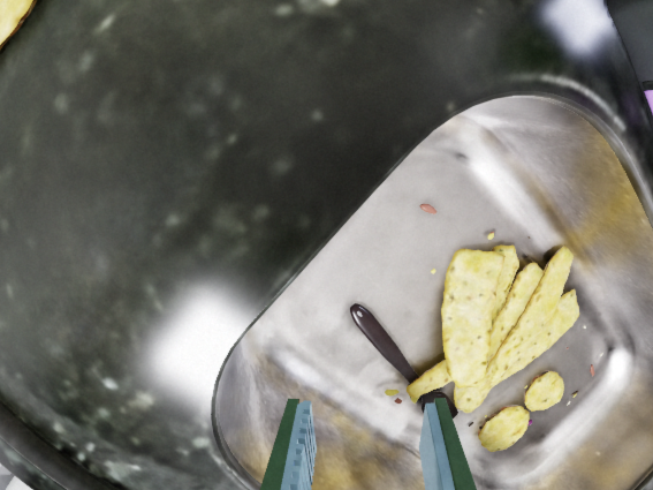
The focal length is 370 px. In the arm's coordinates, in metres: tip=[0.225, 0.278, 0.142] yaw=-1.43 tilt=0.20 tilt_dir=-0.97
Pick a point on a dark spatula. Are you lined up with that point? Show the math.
Dark spatula: pixel (357, 310)
Spot straight below the gripper: (318, 247)
Offset right in the picture ≈ 0.036 m
Offset up in the picture ≈ -0.063 m
Picture right, in the arm's axes = (cos(yaw), sin(yaw)) = (cos(-1.43), sin(-1.43)) = (0.140, -0.990)
Picture up, in the arm's axes = (-sin(yaw), cos(yaw)) = (0.990, 0.140)
Move = offset right × picture right + offset up × picture up = 0.036 × (0.140, -0.990) + (-0.063) × (0.990, 0.140) = (-0.057, -0.044) m
New position = tip + move = (0.225, 0.278) + (-0.057, -0.044) = (0.168, 0.234) m
Distance to move = √((-0.057)² + (-0.044)²) = 0.072 m
Lined up (within 0.02 m)? 0.072 ≥ 0.02, so no
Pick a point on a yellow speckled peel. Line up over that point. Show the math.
Yellow speckled peel: pixel (468, 359)
Spot straight below the gripper: (318, 247)
Offset right in the picture ≈ 0.152 m
Offset up in the picture ≈ -0.125 m
Picture right, in the arm's axes = (cos(yaw), sin(yaw)) = (cos(-1.43), sin(-1.43)) = (0.140, -0.990)
Picture up, in the arm's axes = (-sin(yaw), cos(yaw)) = (0.990, 0.140)
Move = offset right × picture right + offset up × picture up = 0.152 × (0.140, -0.990) + (-0.125) × (0.990, 0.140) = (-0.102, -0.168) m
New position = tip + move = (0.225, 0.278) + (-0.102, -0.168) = (0.123, 0.110) m
Distance to move = √((-0.102)² + (-0.168)²) = 0.197 m
Already lined up (within 0.02 m)? 0.197 ≥ 0.02, so no
